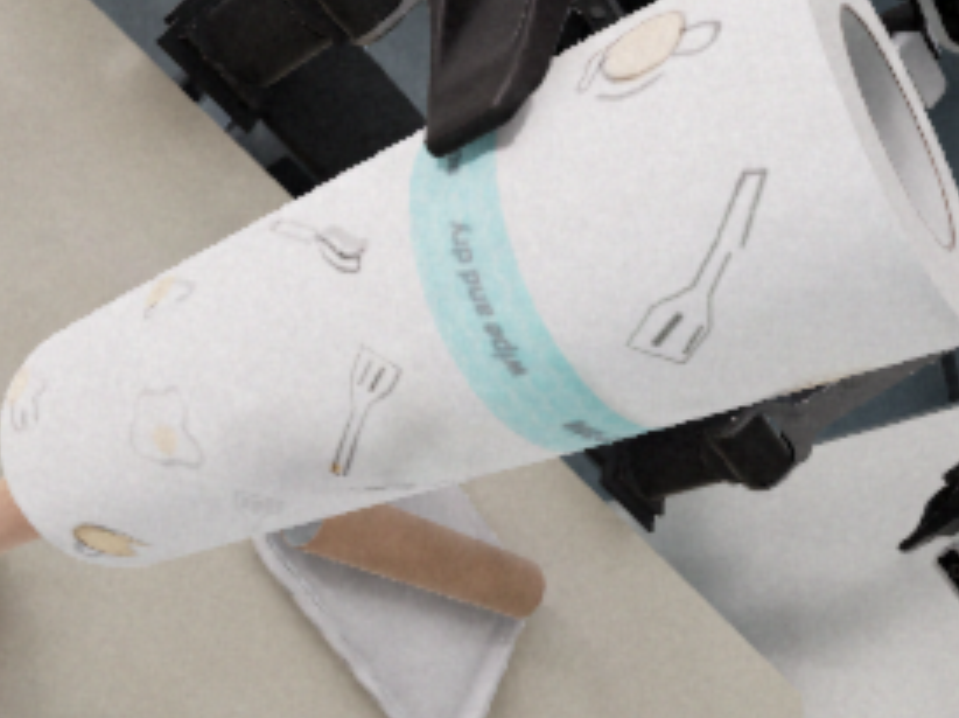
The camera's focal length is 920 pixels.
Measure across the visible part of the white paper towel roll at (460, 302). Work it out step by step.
Real size: about 24.8 cm
Opposite edges: (7, 484), (927, 116)
Size in pixels = sqrt((927 - 7)^2 + (484 - 116)^2) = 991 px
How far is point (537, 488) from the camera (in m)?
0.913
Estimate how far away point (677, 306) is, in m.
0.153
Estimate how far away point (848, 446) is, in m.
1.428
